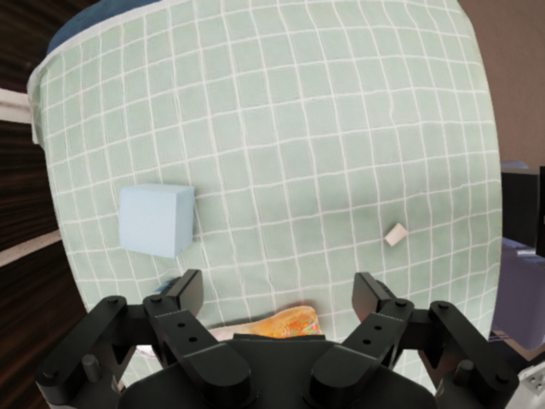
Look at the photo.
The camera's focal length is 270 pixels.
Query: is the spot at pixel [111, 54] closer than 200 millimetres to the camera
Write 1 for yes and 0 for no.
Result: 0
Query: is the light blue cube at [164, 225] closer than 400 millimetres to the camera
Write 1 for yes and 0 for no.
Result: 1
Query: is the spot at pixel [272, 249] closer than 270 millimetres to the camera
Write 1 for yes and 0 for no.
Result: 0
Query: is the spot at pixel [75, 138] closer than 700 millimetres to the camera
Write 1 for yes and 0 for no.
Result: 1
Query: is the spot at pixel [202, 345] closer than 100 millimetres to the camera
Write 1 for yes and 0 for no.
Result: 1
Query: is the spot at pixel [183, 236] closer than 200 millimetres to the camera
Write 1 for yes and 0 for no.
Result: 0
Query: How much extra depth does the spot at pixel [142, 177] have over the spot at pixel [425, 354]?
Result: 235 millimetres
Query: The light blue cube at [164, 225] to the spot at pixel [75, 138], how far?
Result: 222 millimetres
